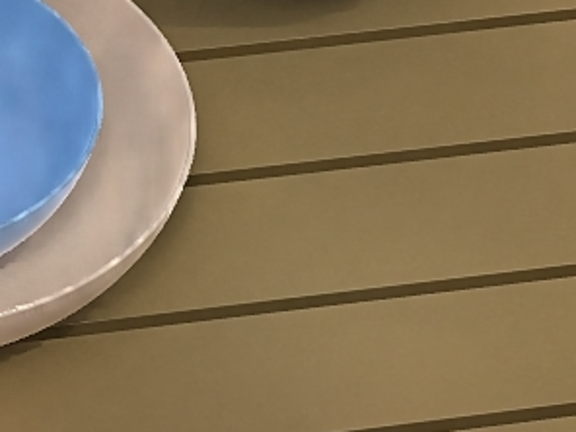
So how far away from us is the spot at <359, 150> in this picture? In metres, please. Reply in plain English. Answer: Looks like 1.48 meters.
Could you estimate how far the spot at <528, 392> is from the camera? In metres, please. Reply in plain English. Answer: Roughly 1.41 meters.
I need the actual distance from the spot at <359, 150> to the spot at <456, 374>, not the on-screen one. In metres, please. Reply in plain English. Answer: That's roughly 0.10 meters.
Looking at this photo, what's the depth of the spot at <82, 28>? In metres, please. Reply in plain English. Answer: It's 1.49 meters away.
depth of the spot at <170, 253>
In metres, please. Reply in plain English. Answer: The camera is 1.44 meters from the spot at <170, 253>.
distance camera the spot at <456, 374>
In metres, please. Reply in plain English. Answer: It's roughly 1.41 meters from the lens.
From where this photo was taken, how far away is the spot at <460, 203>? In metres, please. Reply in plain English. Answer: It's 1.46 meters away.
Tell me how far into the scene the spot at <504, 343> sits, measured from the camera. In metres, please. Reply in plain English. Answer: Roughly 1.42 meters from the viewpoint.
